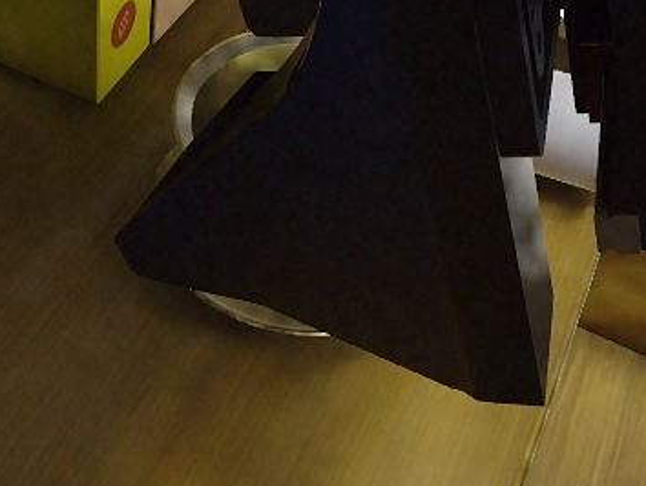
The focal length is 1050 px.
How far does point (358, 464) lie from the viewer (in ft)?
1.047

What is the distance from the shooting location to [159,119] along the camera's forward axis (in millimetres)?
393

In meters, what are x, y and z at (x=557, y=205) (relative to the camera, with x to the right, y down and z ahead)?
(0.085, -0.014, 0.398)

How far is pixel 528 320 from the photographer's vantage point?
0.513ft

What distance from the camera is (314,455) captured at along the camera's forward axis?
31.8 cm

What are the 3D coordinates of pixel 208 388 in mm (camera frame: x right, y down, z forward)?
(-35, 44, 326)

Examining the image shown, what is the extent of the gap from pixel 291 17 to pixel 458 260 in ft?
0.396

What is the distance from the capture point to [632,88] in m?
0.155

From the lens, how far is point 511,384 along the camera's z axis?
0.168 meters

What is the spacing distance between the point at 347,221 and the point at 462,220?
0.069 feet

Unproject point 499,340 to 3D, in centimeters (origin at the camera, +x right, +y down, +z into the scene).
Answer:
(2.5, 1.4, 16.1)

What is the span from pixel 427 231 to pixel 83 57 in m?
0.258

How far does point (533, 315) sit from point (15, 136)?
263 mm

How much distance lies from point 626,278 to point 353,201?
0.364 meters

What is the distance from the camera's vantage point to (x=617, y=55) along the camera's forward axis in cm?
15.1

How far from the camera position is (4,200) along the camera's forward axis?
0.357 metres

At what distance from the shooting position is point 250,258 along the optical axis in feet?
0.614
